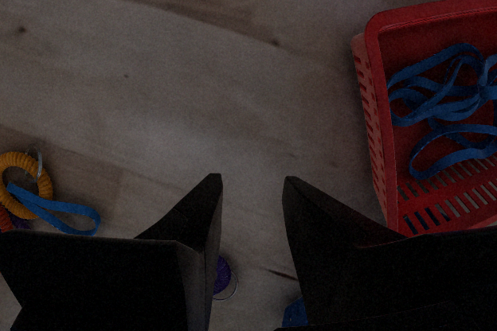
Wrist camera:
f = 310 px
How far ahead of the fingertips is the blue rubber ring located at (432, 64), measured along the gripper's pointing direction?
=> Something like 5.4 centimetres.
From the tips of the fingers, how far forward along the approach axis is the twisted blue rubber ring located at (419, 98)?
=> 4.4 centimetres from the fingertips.
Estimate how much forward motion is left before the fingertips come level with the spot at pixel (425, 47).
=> About 5.7 centimetres, forward only.
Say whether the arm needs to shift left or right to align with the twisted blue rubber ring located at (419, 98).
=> Should be right.
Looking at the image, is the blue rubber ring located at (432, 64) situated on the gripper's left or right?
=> Going by the photo, right.
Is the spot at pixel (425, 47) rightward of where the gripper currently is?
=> Yep
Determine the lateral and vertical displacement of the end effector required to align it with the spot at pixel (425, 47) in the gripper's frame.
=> It's 10.4 centimetres right and 5.5 centimetres up in the gripper's frame.
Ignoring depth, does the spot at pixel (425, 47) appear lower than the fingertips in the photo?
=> Nope.
